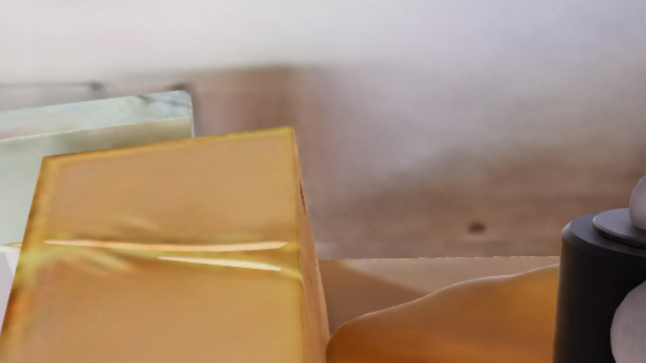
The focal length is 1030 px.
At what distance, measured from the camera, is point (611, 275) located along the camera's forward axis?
395 mm

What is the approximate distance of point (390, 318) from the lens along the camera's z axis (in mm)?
896

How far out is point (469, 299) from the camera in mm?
855

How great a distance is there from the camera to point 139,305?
78.0 cm

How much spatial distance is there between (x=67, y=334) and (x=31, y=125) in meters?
0.334

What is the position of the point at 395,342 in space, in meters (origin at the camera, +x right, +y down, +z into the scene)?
(0.060, 0.135, 0.857)

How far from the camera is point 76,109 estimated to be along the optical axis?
1.076 m

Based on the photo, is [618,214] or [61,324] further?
[61,324]

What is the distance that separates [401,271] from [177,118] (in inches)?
11.77

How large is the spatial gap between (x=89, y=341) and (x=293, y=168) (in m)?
0.241

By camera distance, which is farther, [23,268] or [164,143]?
[164,143]

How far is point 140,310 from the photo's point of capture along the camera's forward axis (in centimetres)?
77.6

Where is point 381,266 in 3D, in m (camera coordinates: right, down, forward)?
(0.065, 0.094, 1.136)

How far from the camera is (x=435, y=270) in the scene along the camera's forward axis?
3.690ft

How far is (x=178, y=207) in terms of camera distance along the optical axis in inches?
34.11

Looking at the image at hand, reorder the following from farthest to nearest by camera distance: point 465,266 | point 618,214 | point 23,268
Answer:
point 465,266 > point 23,268 > point 618,214

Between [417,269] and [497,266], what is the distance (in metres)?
0.088

